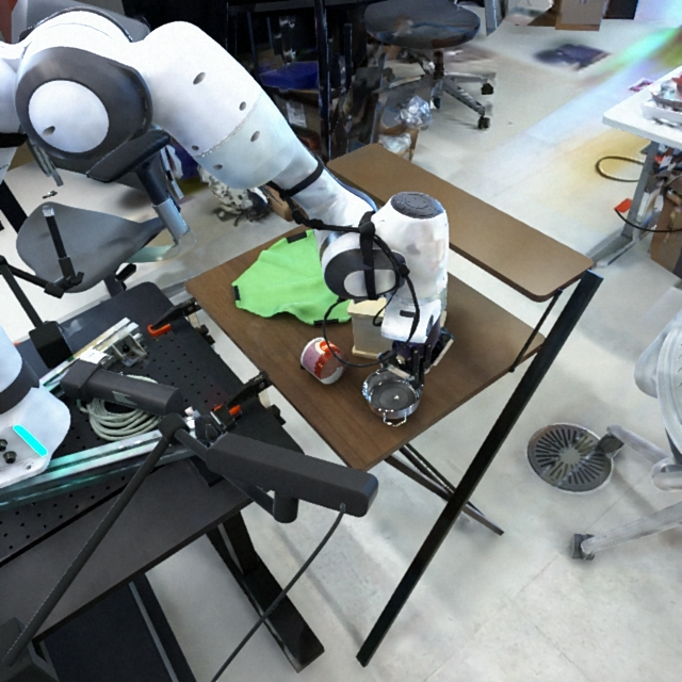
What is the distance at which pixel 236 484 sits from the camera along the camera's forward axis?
0.704m

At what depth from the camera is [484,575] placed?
1.564 metres

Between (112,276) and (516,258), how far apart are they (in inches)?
55.07

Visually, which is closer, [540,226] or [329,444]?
[329,444]

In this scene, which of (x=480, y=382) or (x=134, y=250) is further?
(x=134, y=250)

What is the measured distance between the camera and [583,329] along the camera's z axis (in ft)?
6.914

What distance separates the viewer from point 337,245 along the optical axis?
32.50 inches

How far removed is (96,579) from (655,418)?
159.6 centimetres

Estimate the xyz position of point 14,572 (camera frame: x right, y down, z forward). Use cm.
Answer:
(-46.3, 32.9, 88.6)

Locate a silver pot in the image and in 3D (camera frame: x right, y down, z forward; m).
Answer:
(390, 392), at (0.085, 0.089, 1.070)

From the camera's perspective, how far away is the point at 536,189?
8.874 feet

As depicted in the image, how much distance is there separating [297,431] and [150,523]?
3.345ft

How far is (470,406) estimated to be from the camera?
193.2 centimetres

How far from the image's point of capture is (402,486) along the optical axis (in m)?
1.762

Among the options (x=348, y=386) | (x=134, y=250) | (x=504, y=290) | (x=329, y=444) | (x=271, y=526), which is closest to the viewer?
(x=329, y=444)

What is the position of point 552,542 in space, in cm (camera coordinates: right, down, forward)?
(54.4, 51.9, 160.5)

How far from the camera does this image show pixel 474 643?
145.7cm

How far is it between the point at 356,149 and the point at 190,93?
2.855ft
